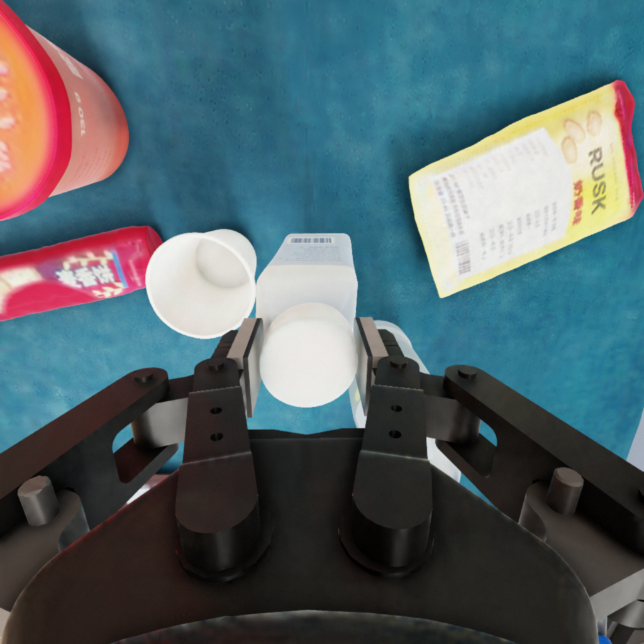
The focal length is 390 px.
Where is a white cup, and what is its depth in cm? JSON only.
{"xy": [207, 293], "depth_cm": 32.3}
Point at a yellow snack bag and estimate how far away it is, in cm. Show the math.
Location: (582, 183)
Edge pixels: (420, 236), (633, 143)
Apparent span = √((633 - 420)² + (236 - 143)²) = 232 px
Physical span ≈ 18.3 cm
Distance = focal length × physical span / apparent span = 390 × 18.3 / 232 = 30.8 cm
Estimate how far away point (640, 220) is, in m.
0.339
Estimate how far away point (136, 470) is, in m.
0.101
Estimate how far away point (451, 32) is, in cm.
28.3
